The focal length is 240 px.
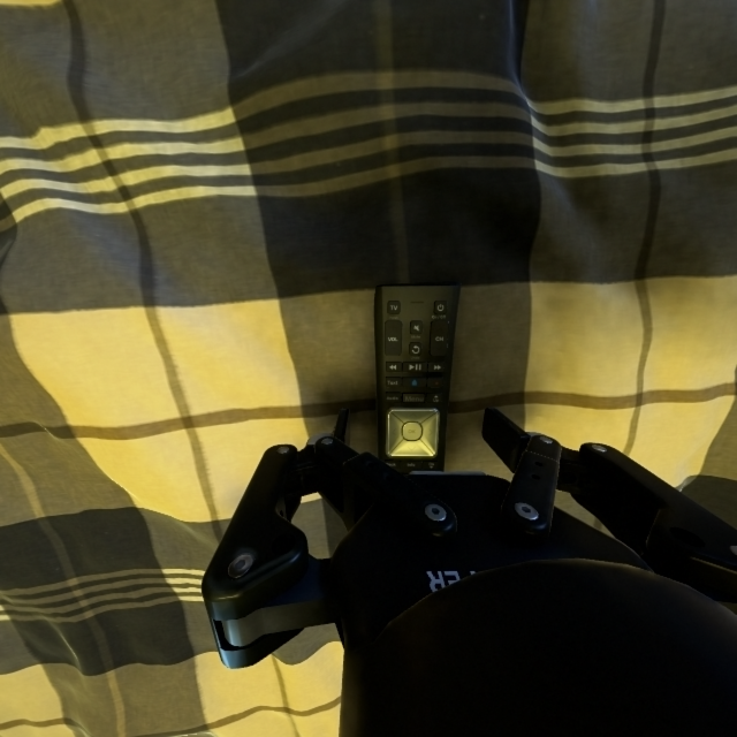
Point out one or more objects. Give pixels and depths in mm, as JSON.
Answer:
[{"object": "remote control", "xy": [417, 355], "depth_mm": 145}]

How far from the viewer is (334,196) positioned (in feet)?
0.468

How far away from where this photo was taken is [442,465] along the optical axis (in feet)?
0.536

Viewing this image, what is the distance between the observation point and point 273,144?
0.428 feet

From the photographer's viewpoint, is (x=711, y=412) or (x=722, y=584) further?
(x=711, y=412)

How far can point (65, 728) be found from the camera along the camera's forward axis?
24.9cm

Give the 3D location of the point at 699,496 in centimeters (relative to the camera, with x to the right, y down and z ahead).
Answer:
(26.9, 10.4, 19.8)

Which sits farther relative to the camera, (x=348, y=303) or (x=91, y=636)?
(x=91, y=636)

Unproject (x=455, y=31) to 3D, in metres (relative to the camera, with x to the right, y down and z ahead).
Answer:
(0.039, -0.152, 0.110)

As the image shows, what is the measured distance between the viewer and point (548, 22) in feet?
0.388

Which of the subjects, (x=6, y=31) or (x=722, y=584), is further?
(x=6, y=31)

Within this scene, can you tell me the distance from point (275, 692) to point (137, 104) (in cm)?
46.7

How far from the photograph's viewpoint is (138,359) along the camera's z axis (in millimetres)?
152

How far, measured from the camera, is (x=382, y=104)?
119mm

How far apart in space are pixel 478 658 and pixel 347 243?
0.154 metres

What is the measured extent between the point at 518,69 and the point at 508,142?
0.042m

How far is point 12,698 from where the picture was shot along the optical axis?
0.239 m

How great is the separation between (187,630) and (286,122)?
39.8cm
